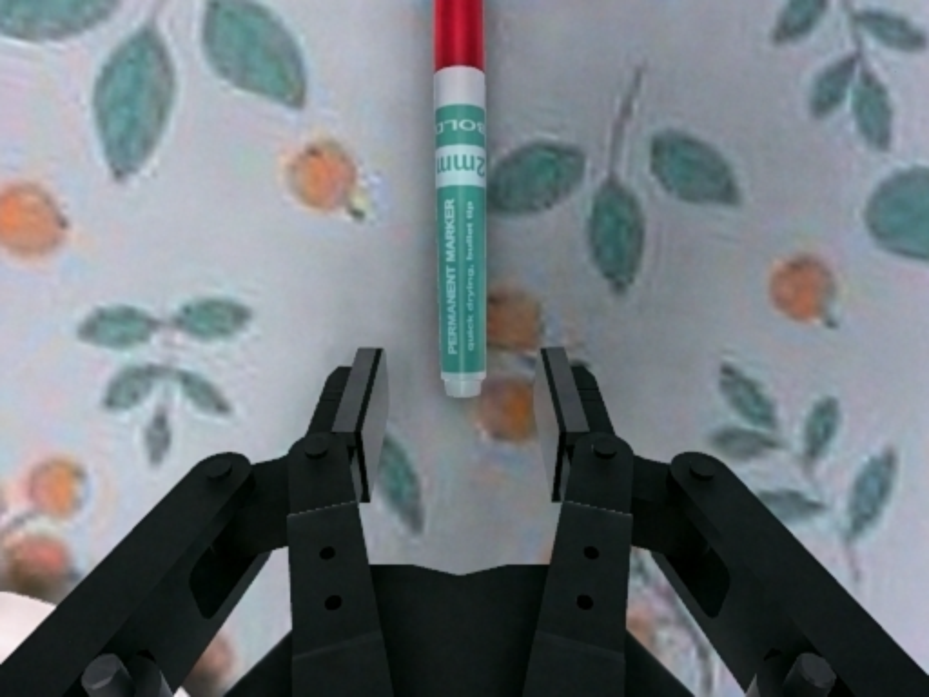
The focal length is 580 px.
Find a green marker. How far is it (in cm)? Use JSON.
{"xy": [465, 196], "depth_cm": 17.8}
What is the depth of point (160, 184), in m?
0.193
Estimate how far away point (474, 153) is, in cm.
17.8
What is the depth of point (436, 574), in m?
0.097
